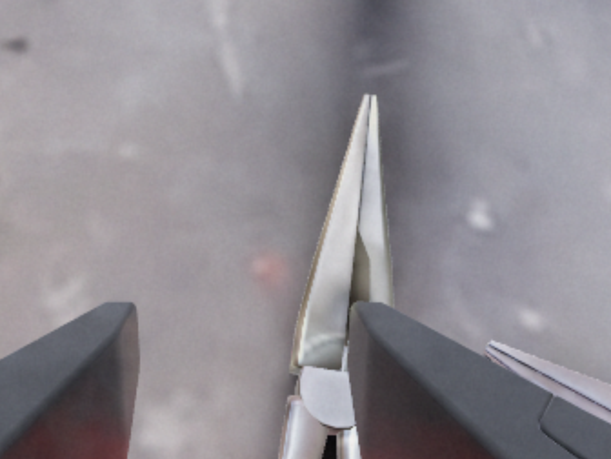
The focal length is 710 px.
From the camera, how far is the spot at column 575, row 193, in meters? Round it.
0.17 metres
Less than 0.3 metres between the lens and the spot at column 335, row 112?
yes
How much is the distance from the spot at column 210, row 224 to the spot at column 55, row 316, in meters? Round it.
0.04 metres
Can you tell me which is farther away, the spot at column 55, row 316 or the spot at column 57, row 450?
the spot at column 55, row 316
